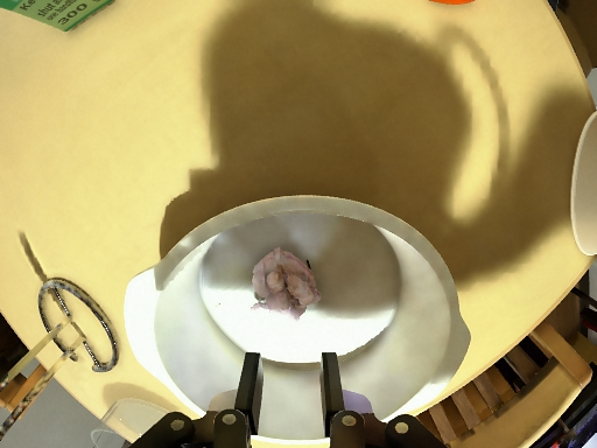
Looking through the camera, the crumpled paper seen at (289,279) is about 19.8 cm away.
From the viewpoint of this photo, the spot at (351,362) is 25.3 cm away.
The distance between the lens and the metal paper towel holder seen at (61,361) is 20.4 cm.
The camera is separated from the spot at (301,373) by 25.6 cm.
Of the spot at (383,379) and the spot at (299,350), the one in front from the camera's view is the spot at (383,379).
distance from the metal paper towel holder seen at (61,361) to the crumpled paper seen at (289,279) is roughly 28.2 cm
